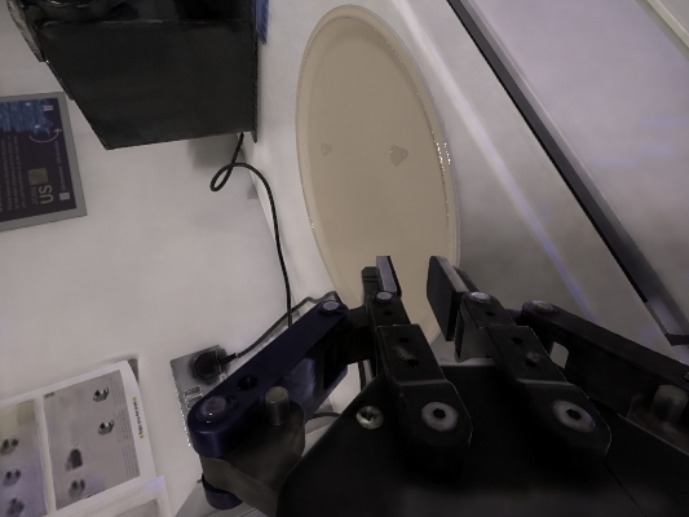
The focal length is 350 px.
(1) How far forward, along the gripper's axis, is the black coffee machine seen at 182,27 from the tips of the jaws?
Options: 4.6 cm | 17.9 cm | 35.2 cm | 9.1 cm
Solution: 35.2 cm
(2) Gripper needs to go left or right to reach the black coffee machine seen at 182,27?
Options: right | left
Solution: left
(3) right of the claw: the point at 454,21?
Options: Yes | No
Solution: Yes
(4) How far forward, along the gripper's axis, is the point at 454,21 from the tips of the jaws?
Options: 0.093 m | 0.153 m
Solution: 0.093 m
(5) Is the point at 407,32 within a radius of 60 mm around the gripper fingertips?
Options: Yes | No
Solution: No
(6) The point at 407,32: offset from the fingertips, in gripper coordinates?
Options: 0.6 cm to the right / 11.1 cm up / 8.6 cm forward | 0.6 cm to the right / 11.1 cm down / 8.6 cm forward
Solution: 0.6 cm to the right / 11.1 cm up / 8.6 cm forward
